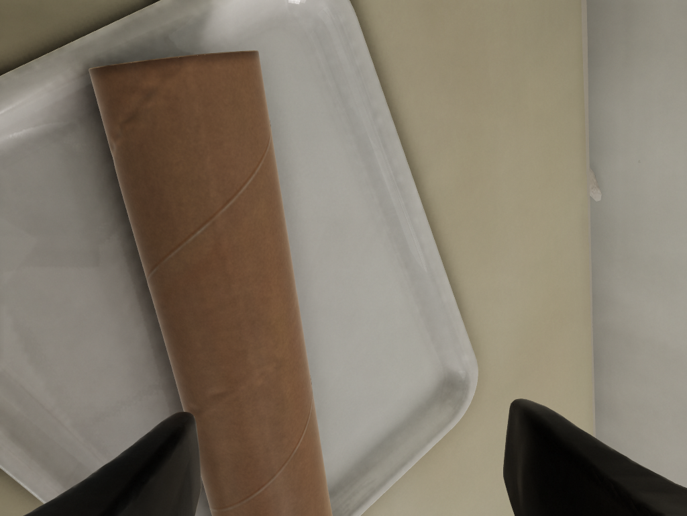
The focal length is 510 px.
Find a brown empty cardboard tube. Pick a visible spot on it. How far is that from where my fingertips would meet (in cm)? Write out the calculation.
Where the fingertips would meet: at (346, 448), depth ≈ 11.6 cm
Brown empty cardboard tube: at (234, 211), depth ≈ 14.9 cm
Ahead = object depth - fingertip depth = 14.9 - 11.6 = 3.3 cm
Right of the fingertips ≈ -3.3 cm
Down from the fingertips ≈ -5.7 cm
Straight-line distance = √(ahead² + right² + down²) = √(3.3² + (-3.3)² + (-5.7)²) = 7.4 cm
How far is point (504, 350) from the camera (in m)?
0.331
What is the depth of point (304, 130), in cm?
21.1
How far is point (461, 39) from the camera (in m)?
0.244
